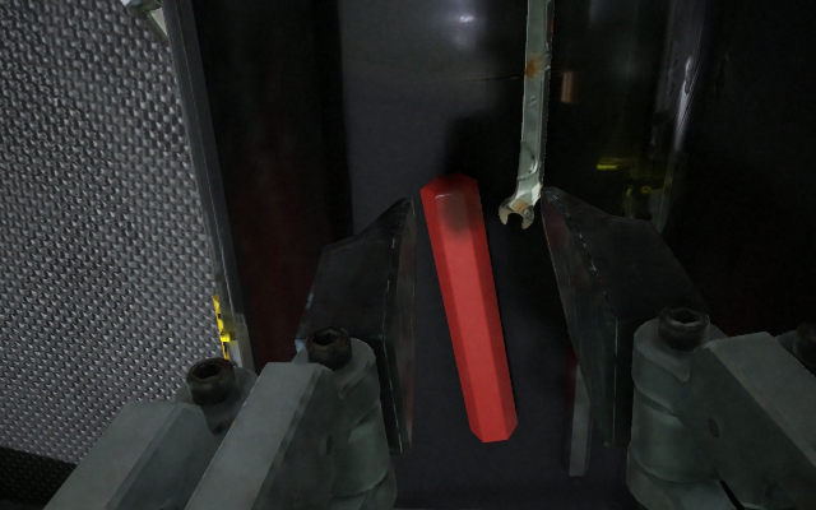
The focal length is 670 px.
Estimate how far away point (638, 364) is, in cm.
7.4
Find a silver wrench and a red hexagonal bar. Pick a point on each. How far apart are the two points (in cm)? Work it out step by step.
Silver wrench: at (538, 115), depth ≈ 28.0 cm
Red hexagonal bar: at (472, 270), depth ≈ 29.6 cm
Difference across the image ≈ 7.0 cm
Depth difference = 29.6 - 28.0 = 1.6 cm
Distance = √(difference across the image² + depth difference²) = √(7.0² + 1.6²) = 7.2 cm
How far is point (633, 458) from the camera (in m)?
0.08
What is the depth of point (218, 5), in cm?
16.5
